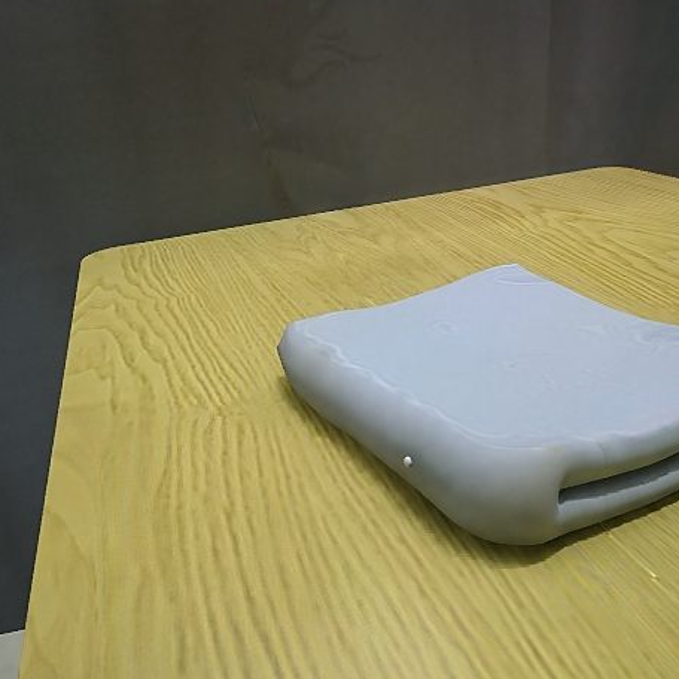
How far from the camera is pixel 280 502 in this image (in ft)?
0.900

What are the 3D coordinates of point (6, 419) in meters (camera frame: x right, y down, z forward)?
(-0.339, 0.081, 0.704)

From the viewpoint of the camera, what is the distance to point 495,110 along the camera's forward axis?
0.741m

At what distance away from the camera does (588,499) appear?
23.1 centimetres

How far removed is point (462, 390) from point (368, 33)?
506mm

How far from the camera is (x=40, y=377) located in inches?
28.09

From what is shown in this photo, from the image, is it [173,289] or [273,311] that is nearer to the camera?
[273,311]

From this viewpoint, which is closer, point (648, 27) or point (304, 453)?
point (304, 453)

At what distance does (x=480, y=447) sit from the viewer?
0.228 m

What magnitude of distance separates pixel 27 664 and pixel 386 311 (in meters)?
0.233

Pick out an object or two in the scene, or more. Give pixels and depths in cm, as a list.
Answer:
- light grey folded towel (563, 444): 22.1 cm

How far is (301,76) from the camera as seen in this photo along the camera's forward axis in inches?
26.20

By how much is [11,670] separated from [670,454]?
4.028ft

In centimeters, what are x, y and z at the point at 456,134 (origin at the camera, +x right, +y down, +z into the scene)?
(12.6, -22.1, 73.9)

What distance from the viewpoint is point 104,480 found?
0.301 m

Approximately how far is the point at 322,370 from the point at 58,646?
0.492 feet

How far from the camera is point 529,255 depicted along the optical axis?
52.8 cm

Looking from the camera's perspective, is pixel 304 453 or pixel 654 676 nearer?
pixel 654 676
